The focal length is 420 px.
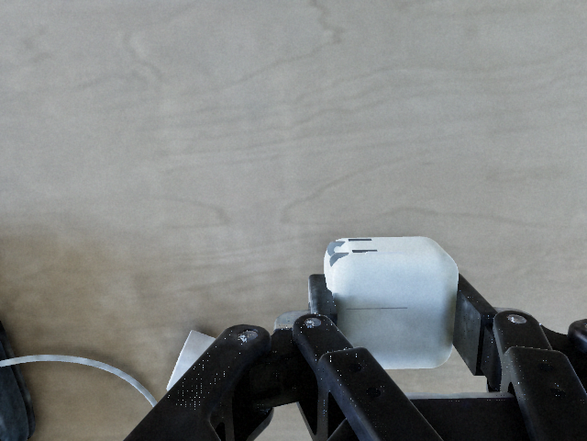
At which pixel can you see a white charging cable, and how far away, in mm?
(116, 370), 229 mm

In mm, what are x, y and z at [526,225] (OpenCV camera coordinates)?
(117, 3, 212)

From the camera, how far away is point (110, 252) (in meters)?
0.217

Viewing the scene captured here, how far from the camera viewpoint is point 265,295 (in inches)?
8.78

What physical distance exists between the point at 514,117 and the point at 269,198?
12.2 centimetres

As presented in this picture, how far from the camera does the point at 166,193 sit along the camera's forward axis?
0.685 feet

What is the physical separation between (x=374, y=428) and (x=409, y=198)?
148mm

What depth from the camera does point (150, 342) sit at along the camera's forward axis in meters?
0.231

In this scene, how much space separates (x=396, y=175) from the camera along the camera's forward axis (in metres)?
0.206

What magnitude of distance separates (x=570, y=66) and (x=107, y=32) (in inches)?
8.24

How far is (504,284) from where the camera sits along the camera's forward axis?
0.724 feet

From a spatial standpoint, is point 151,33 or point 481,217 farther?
point 481,217

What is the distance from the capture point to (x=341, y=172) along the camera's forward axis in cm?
20.6

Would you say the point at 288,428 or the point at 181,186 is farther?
the point at 288,428

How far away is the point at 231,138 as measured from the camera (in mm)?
202

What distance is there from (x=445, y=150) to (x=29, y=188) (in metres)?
0.203

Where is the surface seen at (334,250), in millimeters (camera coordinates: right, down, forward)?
(16, 11, 164)

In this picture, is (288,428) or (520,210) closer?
(520,210)
